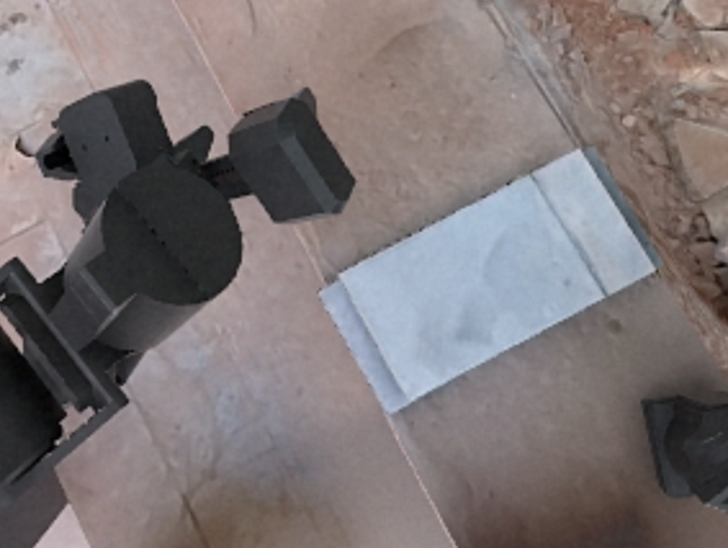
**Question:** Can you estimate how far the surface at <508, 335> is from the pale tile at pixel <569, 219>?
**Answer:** 95 millimeters

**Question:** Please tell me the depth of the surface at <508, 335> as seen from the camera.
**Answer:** 531 millimeters

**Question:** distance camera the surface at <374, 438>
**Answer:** 710 millimeters

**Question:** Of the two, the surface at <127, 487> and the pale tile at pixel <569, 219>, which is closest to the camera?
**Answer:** the pale tile at pixel <569, 219>

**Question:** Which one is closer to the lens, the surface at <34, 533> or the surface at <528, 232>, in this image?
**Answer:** the surface at <528, 232>

